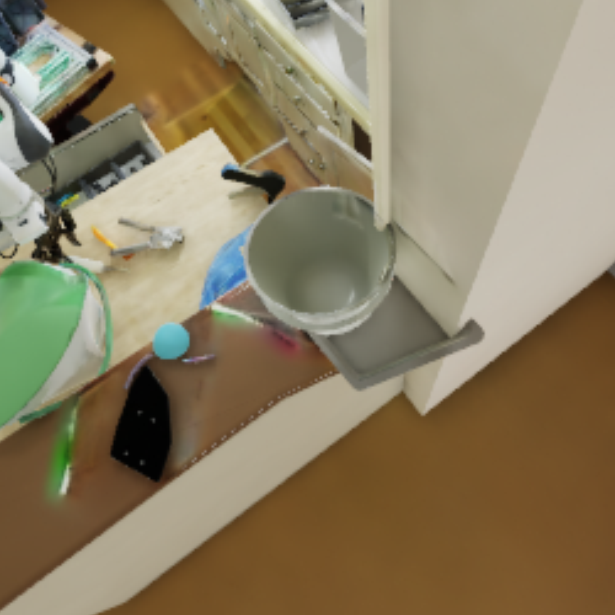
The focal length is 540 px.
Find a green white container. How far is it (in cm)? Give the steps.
Location: (28, 345)
Edge pixels: (31, 261), (31, 418)
Apparent size = 418 - 261 = 157 px
Actual size ~ 31.8 cm
Distance = focal length * actual size / apparent size = 540 * 31.8 / 157 = 109.4 cm
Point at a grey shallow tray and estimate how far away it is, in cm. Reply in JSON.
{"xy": [384, 338], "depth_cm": 107.1}
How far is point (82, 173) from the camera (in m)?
1.661
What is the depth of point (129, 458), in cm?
100.9
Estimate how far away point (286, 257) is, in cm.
105.7
